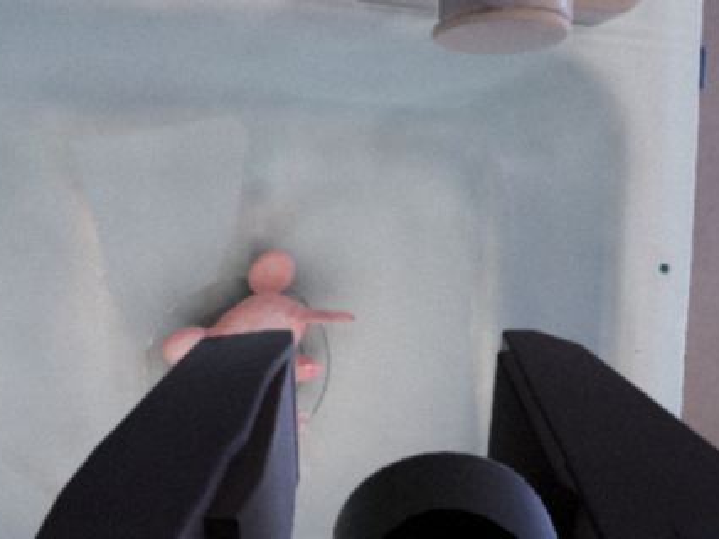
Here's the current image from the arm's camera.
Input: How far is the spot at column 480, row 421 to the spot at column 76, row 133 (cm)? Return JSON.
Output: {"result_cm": 16.9}
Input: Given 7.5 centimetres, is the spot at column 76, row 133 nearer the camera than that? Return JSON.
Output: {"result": false}
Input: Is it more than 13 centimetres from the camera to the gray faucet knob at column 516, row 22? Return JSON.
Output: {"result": false}
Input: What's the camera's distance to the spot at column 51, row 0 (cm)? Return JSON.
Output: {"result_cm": 12.3}
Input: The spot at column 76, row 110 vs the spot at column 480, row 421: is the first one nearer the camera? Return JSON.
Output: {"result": true}
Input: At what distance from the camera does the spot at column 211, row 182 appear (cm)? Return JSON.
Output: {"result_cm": 18.9}
